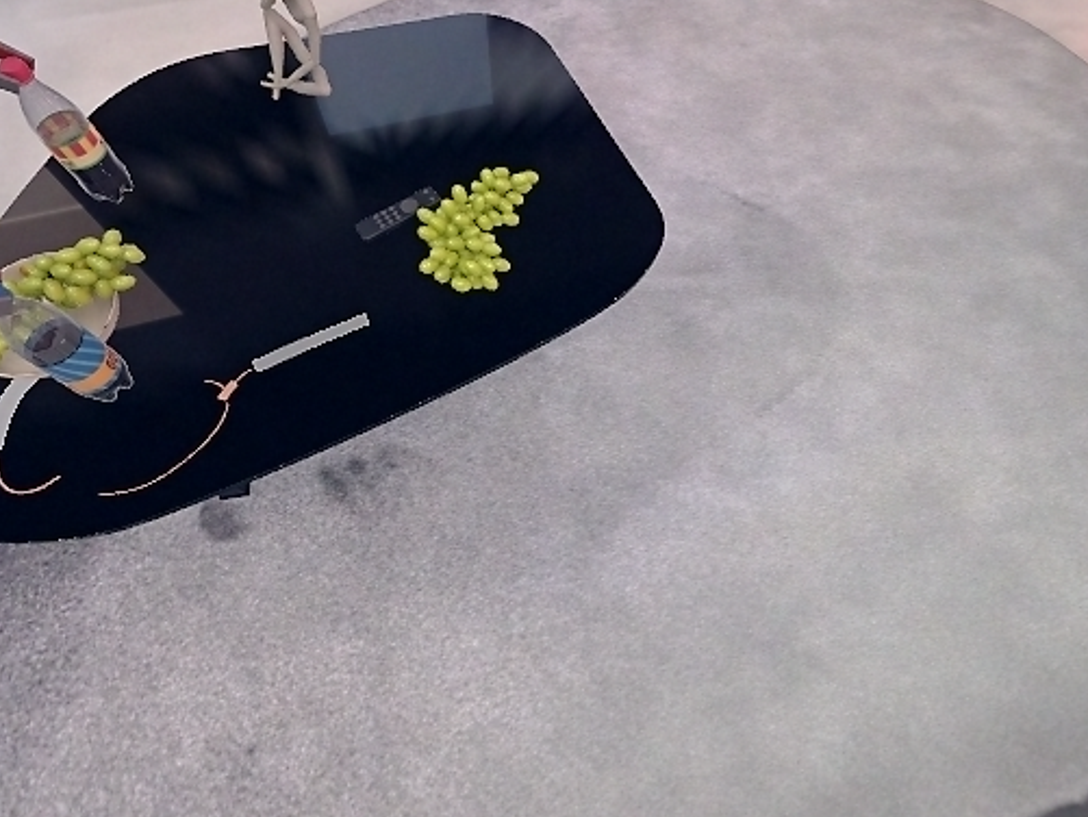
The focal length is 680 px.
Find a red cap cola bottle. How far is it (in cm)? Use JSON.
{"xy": [51, 120], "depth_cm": 87.6}
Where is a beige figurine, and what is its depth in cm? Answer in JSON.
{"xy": [302, 9], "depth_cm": 107.4}
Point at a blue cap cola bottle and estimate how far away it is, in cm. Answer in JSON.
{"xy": [33, 329], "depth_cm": 72.8}
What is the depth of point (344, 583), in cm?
117.7
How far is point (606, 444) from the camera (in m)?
1.319
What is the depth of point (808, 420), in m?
1.365
